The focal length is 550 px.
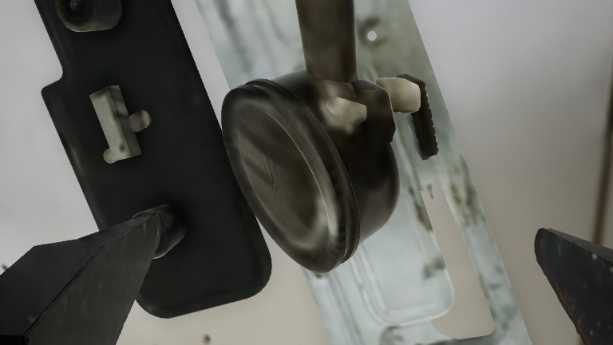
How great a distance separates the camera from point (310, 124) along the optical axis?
6.40 inches

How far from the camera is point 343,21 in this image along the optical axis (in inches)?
7.01

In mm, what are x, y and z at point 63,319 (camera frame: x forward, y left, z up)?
(79, 35, -21)

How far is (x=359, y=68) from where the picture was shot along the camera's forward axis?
0.213 metres

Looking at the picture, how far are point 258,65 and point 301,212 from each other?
74mm

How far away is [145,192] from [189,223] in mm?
25

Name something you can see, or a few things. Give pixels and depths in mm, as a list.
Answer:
- small silver bracket (112, 125): 236 mm

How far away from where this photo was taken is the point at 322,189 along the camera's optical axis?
0.526ft

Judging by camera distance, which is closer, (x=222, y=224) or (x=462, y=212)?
(x=462, y=212)

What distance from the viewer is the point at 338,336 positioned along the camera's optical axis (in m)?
0.237

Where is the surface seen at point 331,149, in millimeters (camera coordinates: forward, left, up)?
(161, -7, 7)

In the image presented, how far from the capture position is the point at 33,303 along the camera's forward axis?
7.6 centimetres

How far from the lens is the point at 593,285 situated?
0.332ft

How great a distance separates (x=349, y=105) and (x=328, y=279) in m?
0.094

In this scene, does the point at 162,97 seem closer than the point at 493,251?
No

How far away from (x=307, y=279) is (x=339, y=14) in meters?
0.114

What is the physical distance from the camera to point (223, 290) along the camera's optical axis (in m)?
0.247

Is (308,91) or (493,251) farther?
(493,251)
